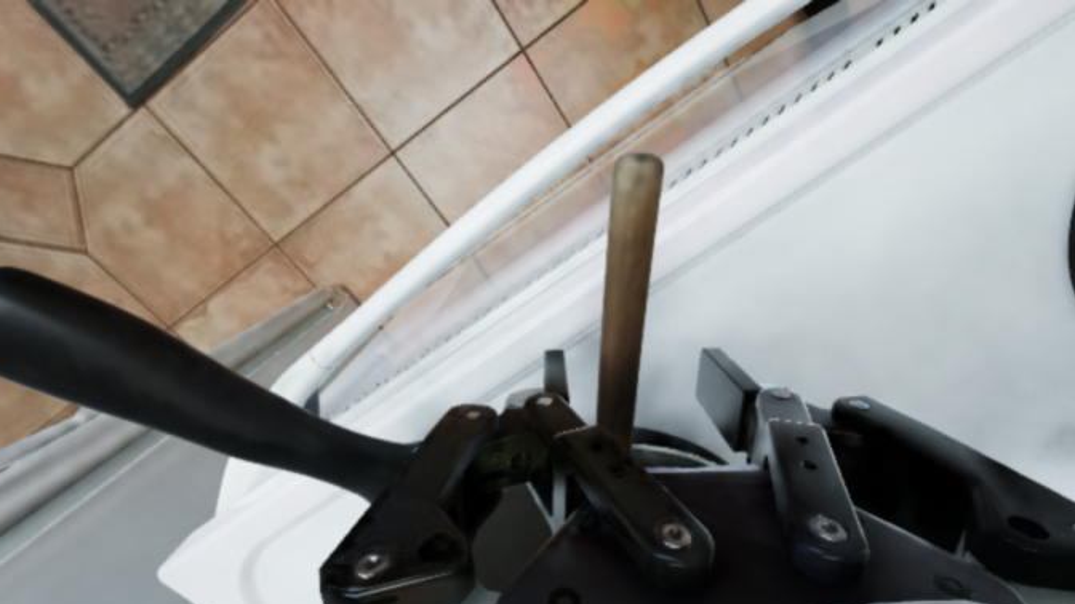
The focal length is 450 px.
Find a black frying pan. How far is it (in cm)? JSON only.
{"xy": [85, 363], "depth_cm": 11.5}
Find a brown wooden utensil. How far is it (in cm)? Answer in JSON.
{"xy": [624, 272], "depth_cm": 14.4}
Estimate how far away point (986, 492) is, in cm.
8.8
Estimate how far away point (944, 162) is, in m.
0.207
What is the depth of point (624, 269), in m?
0.143
